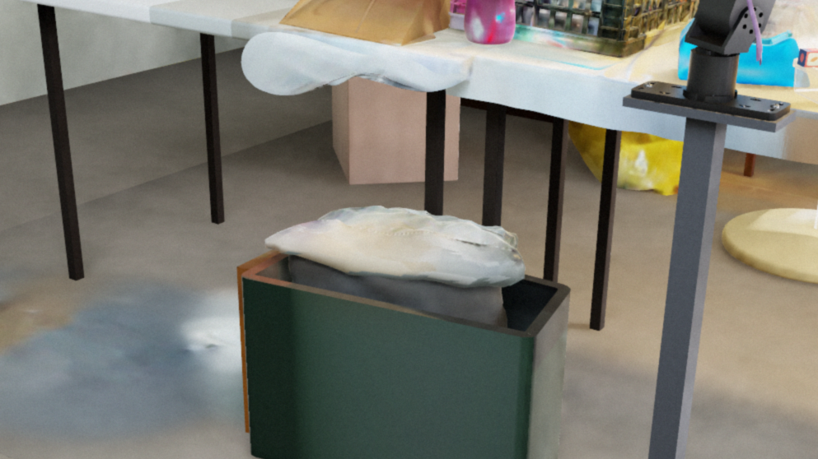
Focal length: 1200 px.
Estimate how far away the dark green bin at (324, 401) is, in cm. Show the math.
Actual size ~ 52.6 cm
Opposite edges: (246, 377), (561, 404)
Size in pixels = sqrt((561 - 246)**2 + (404 - 377)**2) = 316 px
Depth = focal length * actual size / size in pixels = 1200 * 52.6 / 316 = 199.7 cm
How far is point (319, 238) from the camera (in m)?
1.909
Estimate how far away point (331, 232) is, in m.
1.911
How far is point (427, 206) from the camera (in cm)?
211.6
